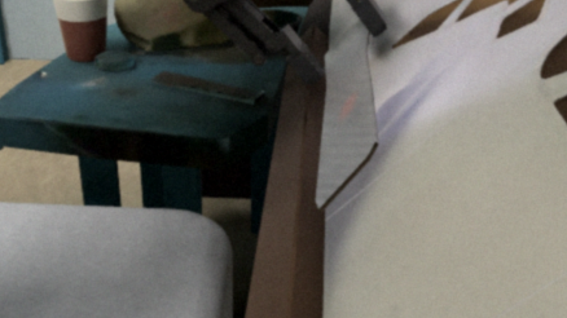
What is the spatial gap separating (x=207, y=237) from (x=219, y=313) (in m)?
0.095

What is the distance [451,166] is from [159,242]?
0.435 metres

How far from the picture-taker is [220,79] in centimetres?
76.6

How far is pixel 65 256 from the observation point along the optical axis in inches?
23.58

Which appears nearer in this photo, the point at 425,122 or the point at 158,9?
the point at 425,122

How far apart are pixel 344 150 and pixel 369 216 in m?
0.026

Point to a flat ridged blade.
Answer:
(351, 75)

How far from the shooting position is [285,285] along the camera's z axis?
0.738 feet

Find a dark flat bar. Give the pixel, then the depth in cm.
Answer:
(233, 91), 72.1 cm

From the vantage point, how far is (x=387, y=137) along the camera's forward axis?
0.281 m

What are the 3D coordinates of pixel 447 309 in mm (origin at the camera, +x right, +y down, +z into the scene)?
(41, 38, 178)

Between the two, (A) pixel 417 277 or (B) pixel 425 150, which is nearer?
(A) pixel 417 277

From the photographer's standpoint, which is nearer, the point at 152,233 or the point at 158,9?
the point at 152,233

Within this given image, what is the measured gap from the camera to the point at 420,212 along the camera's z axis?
0.726ft

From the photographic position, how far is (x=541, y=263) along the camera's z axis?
6.45 inches

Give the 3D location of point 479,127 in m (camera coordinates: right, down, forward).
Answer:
(0.063, -0.010, 0.229)

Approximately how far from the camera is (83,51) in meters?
0.790

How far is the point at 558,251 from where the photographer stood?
0.162 m

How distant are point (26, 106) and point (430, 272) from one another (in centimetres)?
58.1
